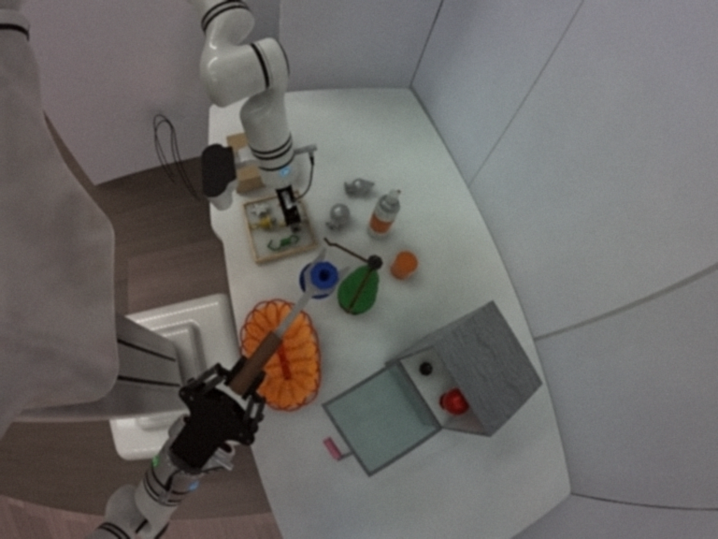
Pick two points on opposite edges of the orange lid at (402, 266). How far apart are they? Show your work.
True size ≈ 5.6 cm
Edges: (393, 275), (414, 255)
Size in the image = sqrt((414 - 393)^2 + (275 - 255)^2) = 29 px
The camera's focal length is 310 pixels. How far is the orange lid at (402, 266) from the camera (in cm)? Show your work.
Distance from the camera = focal length * true size / size in the image = 310 * 5.6 / 29 = 59.9 cm
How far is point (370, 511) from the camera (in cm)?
41.4
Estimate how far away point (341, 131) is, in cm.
71.6
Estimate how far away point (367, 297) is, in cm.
46.3
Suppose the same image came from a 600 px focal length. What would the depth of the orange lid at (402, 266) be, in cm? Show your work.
Distance from the camera = focal length * true size / size in the image = 600 * 5.6 / 29 = 115.9 cm
